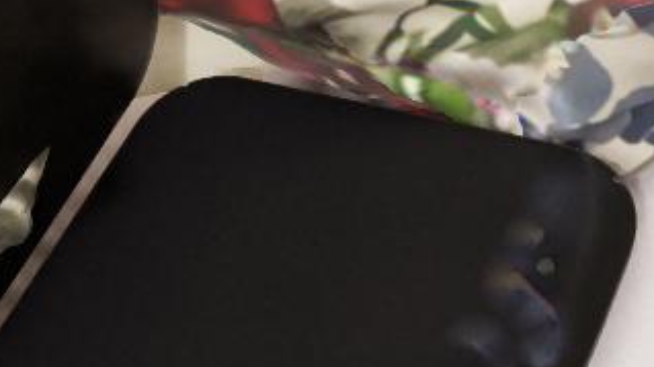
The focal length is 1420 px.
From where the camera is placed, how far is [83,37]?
0.385 meters

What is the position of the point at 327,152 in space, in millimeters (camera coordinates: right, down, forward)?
(0, -9, 416)

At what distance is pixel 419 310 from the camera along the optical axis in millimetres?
375

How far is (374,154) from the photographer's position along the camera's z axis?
0.411 m

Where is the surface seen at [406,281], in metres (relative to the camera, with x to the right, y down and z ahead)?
(0.021, 0.026, 0.382)

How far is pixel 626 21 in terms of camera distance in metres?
0.401

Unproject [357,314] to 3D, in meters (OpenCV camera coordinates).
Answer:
(0.008, 0.035, 0.379)

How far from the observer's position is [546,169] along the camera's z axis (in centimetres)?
39.3

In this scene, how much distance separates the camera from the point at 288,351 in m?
0.377

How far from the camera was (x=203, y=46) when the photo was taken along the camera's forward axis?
1.510 ft

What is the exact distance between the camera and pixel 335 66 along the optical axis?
16.68 inches

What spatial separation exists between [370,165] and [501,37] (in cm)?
5.3

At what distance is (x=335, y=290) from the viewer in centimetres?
38.6
